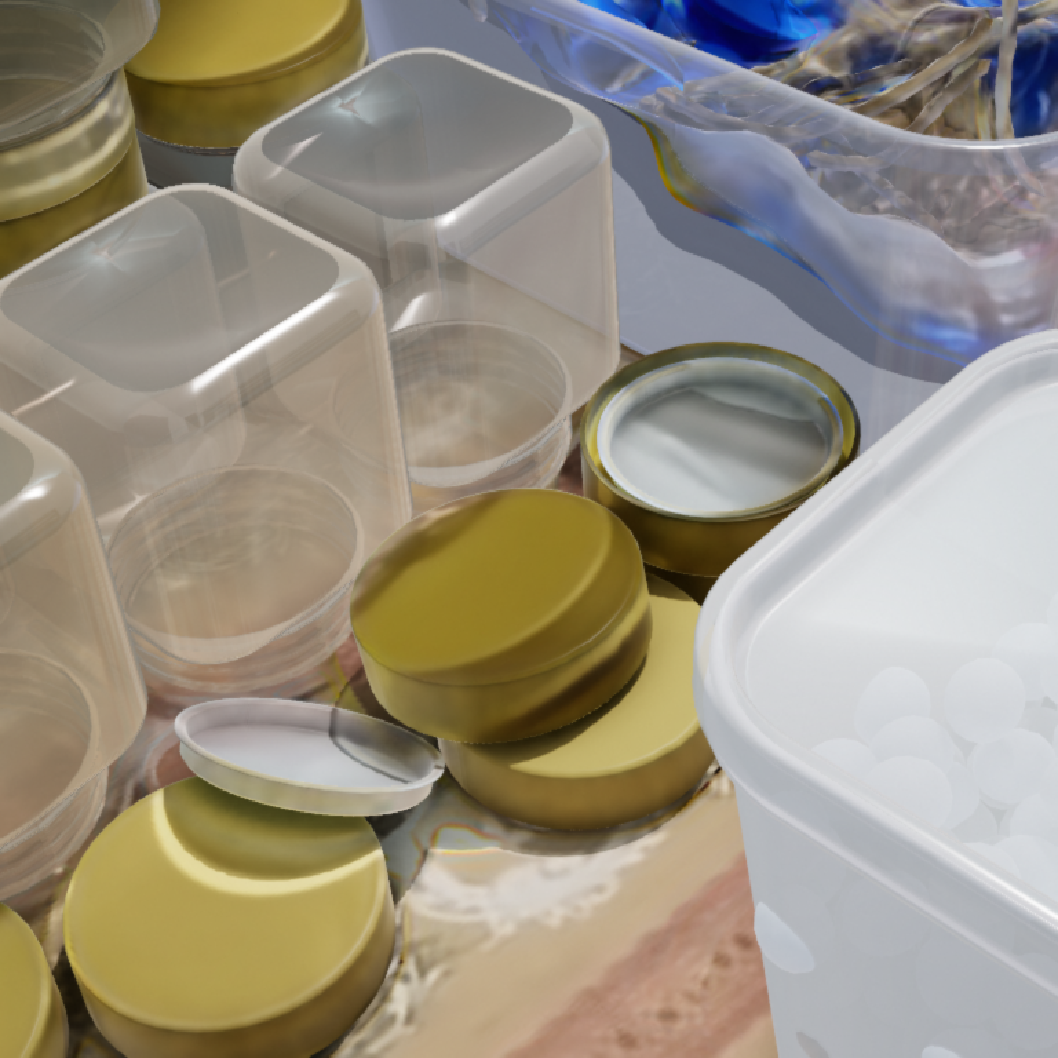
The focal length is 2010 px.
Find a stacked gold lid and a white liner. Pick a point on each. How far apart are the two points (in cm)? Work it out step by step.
Stacked gold lid: pixel (554, 638), depth ≈ 36.7 cm
White liner: pixel (402, 766), depth ≈ 38.3 cm
Difference across the image ≈ 3.8 cm
Depth difference = 38.3 - 36.7 = 1.6 cm
Distance = √(difference across the image² + depth difference²) = √(3.8² + 1.6²) = 4.1 cm
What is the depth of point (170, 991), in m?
0.337
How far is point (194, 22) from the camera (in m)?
0.435
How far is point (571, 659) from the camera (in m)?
0.364
